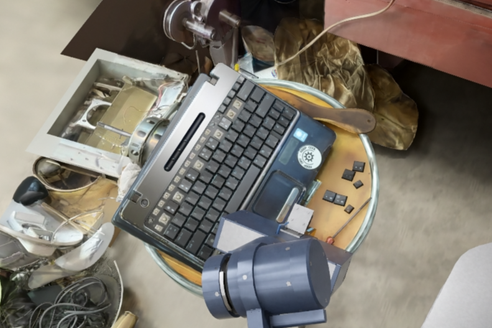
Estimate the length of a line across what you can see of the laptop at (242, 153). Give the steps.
Real size ≈ 28.8 cm
Edge pixels: (180, 254), (278, 97)
Size in the image = sqrt((278 - 180)^2 + (254 - 97)^2) = 185 px
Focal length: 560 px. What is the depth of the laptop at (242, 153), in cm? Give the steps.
Distance from the camera = focal length * real size / size in the image = 560 * 28.8 / 185 = 87.2 cm
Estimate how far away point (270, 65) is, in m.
1.584
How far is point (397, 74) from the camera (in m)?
1.613
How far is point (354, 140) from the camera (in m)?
0.909
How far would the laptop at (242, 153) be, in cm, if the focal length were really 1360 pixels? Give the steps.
Distance from the camera = focal length * real size / size in the image = 1360 * 28.8 / 185 = 211.7 cm
